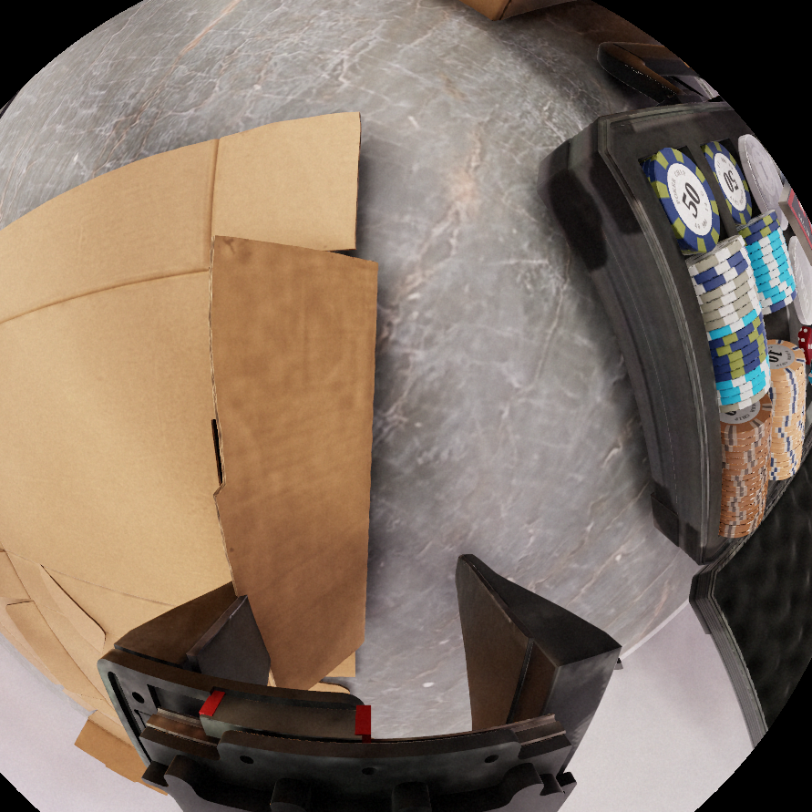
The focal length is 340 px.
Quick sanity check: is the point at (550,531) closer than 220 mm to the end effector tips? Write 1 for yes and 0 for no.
1

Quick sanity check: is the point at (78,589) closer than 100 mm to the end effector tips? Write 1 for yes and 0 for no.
0

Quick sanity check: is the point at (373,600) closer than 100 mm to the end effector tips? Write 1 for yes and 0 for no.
1

